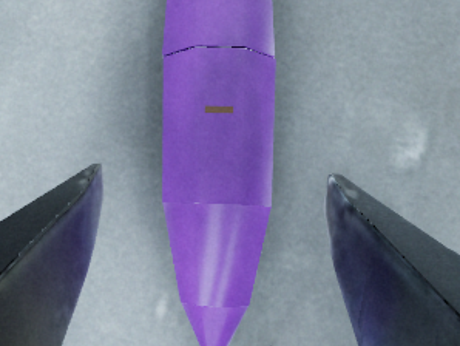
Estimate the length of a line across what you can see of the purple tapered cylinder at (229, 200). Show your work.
Physical span ≈ 3.1 cm
Edges: (162, 199), (271, 201)
Span in the image = √((271 − 162)² + (201 − 199)²) = 109 px
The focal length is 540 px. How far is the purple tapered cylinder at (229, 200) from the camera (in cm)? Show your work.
Depth = focal length × physical span ÷ span in the image = 540 × 3.1 ÷ 109 = 15.4 cm
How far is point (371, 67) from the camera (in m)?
0.185
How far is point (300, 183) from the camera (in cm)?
17.9
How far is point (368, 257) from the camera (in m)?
0.100
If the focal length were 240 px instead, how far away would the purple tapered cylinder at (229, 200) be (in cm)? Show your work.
Depth = focal length × physical span ÷ span in the image = 240 × 3.1 ÷ 109 = 6.8 cm
